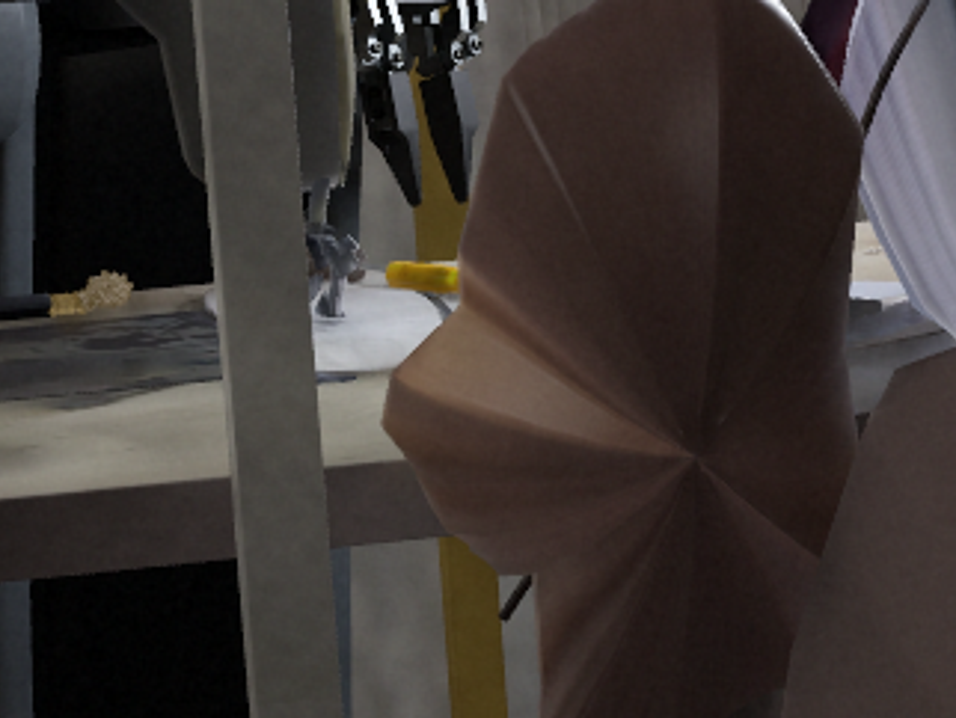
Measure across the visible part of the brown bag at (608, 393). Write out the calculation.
Real size ~ 16.7 cm
Edge pixels: (386, 389), (851, 398)
Size in the image = sqrt((851 - 386)**2 + (398 - 389)**2) = 465 px
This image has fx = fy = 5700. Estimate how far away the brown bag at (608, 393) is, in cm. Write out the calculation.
Depth = focal length * real size / size in the image = 5700 * 16.7 / 465 = 204.7 cm
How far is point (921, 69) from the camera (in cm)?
230.5
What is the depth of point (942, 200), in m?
2.313
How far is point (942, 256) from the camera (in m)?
2.329
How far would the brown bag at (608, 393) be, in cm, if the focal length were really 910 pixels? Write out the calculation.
Depth = focal length * real size / size in the image = 910 * 16.7 / 465 = 32.7 cm
